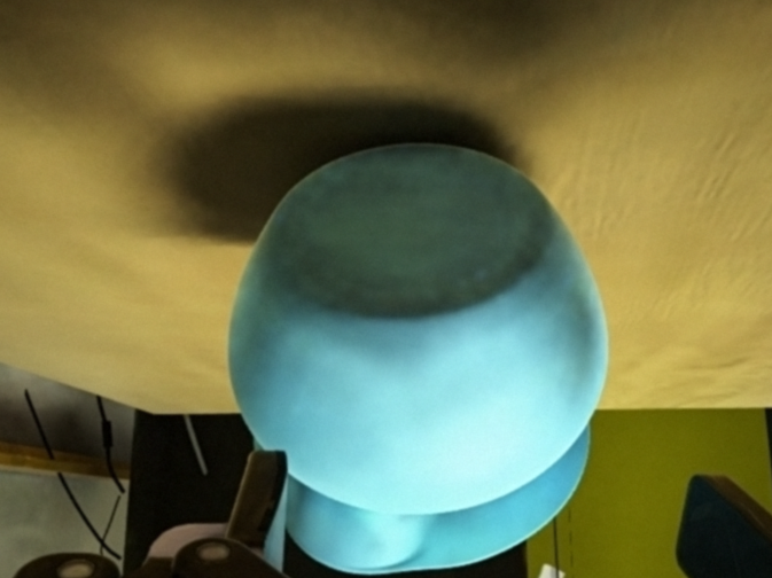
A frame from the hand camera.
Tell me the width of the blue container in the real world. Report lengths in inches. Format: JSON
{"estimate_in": 3.5}
